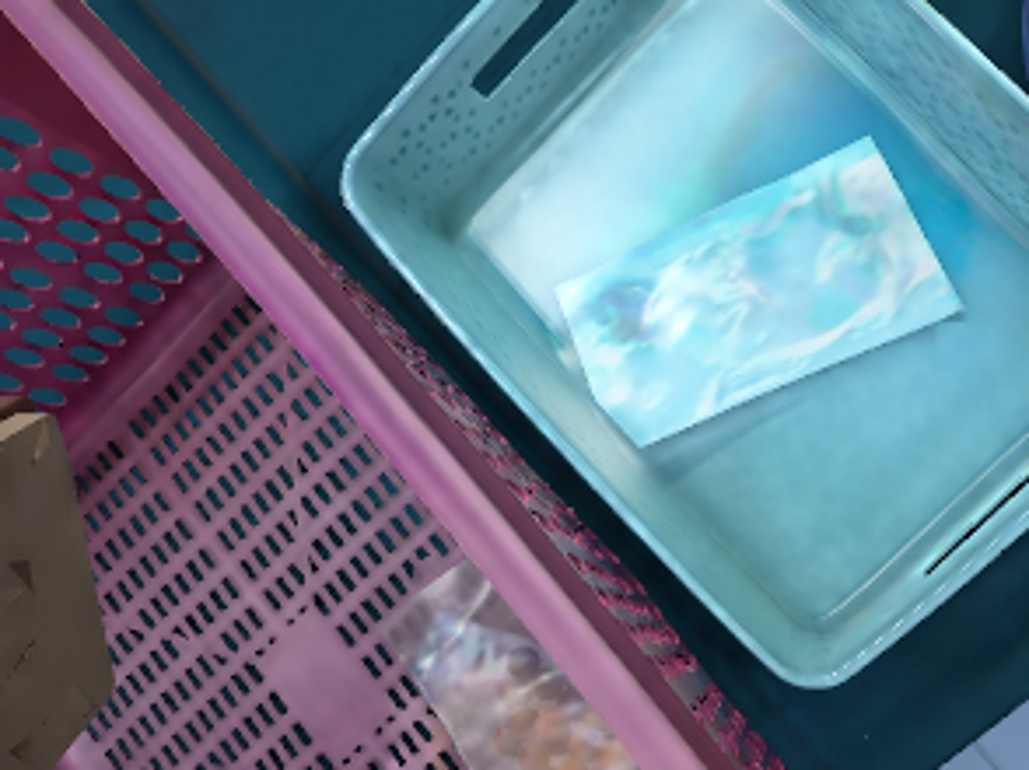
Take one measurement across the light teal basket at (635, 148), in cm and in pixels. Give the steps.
Actual span ≈ 23.5 cm
Edge pixels: (563, 458), (976, 45)
Span in the image = √((976 - 563)² + (458 - 45)²) = 584 px
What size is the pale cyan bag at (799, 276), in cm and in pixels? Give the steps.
Actual span ≈ 17.3 cm
Edge pixels: (588, 377), (916, 221)
Span in the image = √((916 - 588)² + (377 - 221)²) = 363 px
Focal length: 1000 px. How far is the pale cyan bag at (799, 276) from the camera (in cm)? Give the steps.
Depth = focal length · actual span / span in the image = 1000 · 17.3 / 363 = 47.7 cm
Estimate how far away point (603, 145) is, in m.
0.51
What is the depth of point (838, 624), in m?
0.47
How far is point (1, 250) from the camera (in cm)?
48.4
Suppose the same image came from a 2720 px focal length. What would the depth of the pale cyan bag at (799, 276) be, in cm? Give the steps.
Depth = focal length · actual span / span in the image = 2720 · 17.3 / 363 = 129.6 cm
